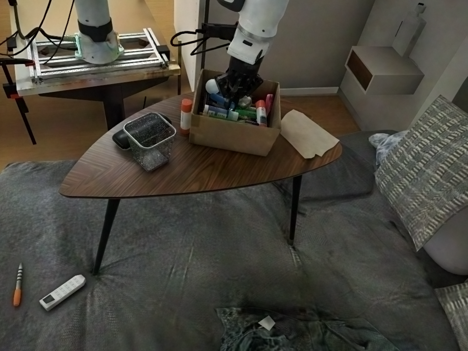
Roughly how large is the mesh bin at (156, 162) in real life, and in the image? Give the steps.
True size ≈ 13.2 cm
Opposite edges: (141, 115), (164, 163)
Apparent size = √((164 − 141)² + (163 − 115)²) = 53 px
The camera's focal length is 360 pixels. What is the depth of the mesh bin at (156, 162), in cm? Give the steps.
Distance = focal length × true size ÷ apparent size = 360 × 13.2 ÷ 53 = 89.7 cm
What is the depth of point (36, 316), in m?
1.087
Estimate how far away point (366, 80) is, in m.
2.023
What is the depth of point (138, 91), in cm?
153.8
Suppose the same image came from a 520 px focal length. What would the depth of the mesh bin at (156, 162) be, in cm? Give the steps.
Distance = focal length × true size ÷ apparent size = 520 × 13.2 ÷ 53 = 129.5 cm
